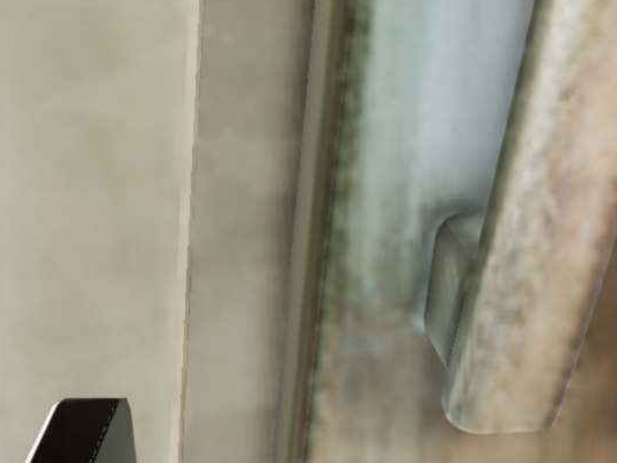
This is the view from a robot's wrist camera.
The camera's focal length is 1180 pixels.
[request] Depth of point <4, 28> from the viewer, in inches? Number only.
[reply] 6.5
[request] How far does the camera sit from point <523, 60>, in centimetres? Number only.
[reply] 16.0
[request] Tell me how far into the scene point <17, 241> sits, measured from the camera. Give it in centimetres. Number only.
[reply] 17.9
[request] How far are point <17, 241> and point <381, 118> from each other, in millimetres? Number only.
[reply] 61
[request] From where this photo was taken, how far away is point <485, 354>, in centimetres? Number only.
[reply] 18.1
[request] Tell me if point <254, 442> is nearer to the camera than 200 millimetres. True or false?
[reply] false
